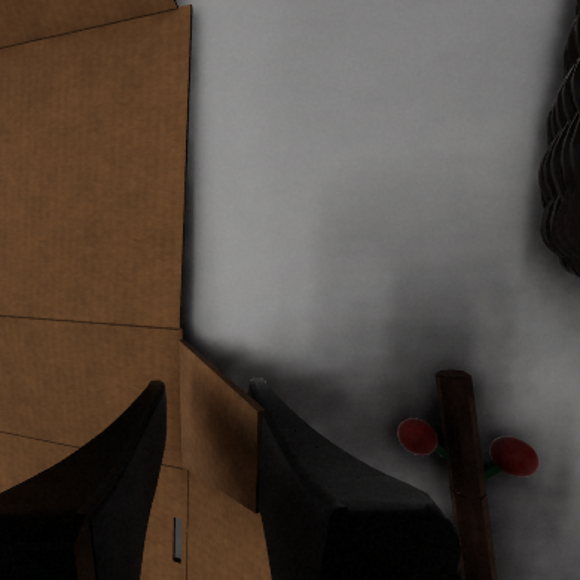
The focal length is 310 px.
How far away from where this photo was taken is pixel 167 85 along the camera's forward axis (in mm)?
141

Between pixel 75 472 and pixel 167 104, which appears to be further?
pixel 167 104

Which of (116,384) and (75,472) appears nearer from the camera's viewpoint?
(75,472)

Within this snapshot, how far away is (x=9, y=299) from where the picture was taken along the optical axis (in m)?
0.14

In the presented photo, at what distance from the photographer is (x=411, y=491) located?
2.29 inches

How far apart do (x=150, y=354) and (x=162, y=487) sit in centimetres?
7.4

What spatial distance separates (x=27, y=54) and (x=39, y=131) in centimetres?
4.5

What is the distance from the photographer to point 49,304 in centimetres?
13.9

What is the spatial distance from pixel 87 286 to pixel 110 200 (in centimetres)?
4.7

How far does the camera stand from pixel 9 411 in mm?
147

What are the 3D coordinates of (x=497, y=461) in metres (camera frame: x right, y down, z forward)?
(0.072, 0.067, 0.141)

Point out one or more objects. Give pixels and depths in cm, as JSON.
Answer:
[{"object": "twig", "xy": [473, 527], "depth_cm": 14.1}]

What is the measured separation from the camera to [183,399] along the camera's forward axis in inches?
5.47

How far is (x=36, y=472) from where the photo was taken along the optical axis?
0.15 meters

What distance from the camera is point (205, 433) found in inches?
4.65

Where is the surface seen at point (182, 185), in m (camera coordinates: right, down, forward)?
(-0.057, -0.050, 0.140)

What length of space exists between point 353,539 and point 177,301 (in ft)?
0.38
